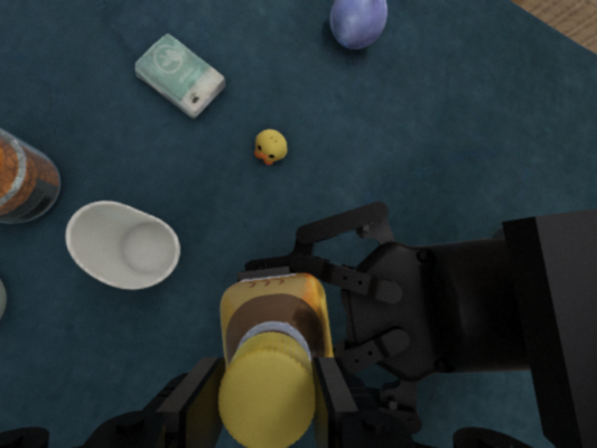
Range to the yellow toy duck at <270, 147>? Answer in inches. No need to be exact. 12 inches.
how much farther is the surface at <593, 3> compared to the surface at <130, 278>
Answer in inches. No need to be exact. 18 inches.
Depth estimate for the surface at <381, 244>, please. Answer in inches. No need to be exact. 8 inches.
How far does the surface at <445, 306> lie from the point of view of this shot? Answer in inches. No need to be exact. 6 inches.
